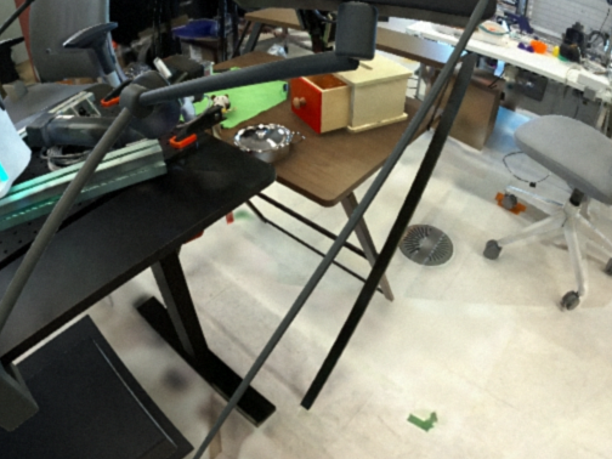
Distance from camera to the grey office chair at column 606, row 175: does it exceed 20 inches? True or false? True.
what is distance of the silver pot lid at column 271, row 135 to the camera
Tell me briefly. That's 27.8 inches.
Compute the norm of the vector from the grey office chair at column 606, row 175 to the silver pot lid at column 271, row 135. Tell me briefly. My estimate is 46.1 inches.
Depth reading at the surface at column 514, row 254? Tell me briefly. It's roughly 59.1 inches from the lens.
How far would I have to move to get from the surface at column 373, row 254 to the surface at column 58, row 7 in a straight line? Tell me briefly. It's about 61.7 inches.
